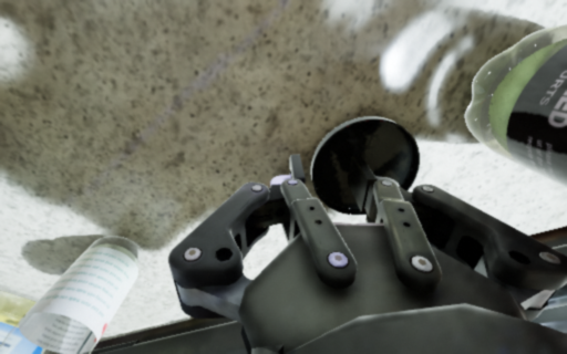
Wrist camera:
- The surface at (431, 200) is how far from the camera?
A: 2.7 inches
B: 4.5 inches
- B
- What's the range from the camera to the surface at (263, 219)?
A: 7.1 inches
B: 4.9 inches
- B
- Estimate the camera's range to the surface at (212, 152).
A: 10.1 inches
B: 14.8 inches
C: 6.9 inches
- C
